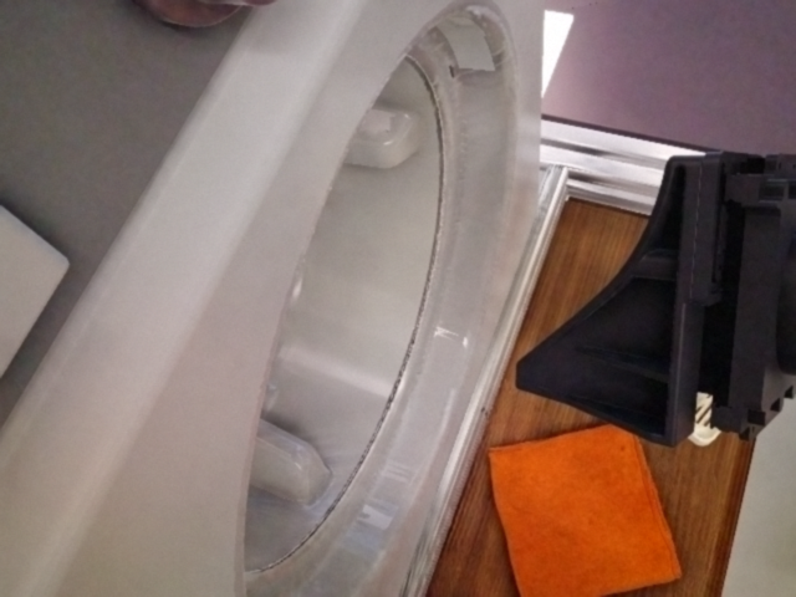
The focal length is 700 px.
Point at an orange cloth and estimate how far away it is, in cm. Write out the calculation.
Position in the image: (611, 541)
Edges: (505, 531), (659, 497)
Span in the image = sqrt((659 - 505)^2 + (531 - 497)^2) = 158 px
Physical span ≈ 10.2 cm
Depth = focal length * physical span / span in the image = 700 * 10.2 / 158 = 45.2 cm
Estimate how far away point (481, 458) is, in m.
0.492
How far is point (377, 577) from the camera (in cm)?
35.7
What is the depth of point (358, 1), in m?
0.166
